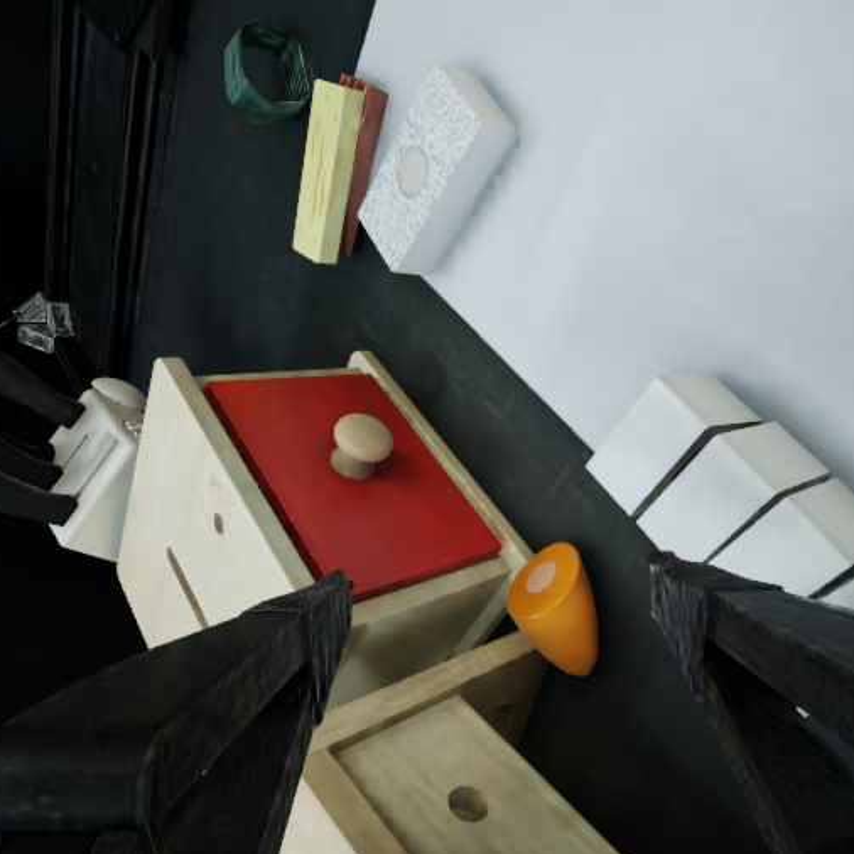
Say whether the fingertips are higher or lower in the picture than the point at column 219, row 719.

higher

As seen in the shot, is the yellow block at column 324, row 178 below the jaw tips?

no

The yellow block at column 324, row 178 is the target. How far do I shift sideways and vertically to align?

left 73 mm; up 68 mm

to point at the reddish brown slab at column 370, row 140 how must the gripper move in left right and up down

left 52 mm; up 83 mm

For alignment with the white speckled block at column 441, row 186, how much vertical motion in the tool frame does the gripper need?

up 69 mm

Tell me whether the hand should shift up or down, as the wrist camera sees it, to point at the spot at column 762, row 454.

up

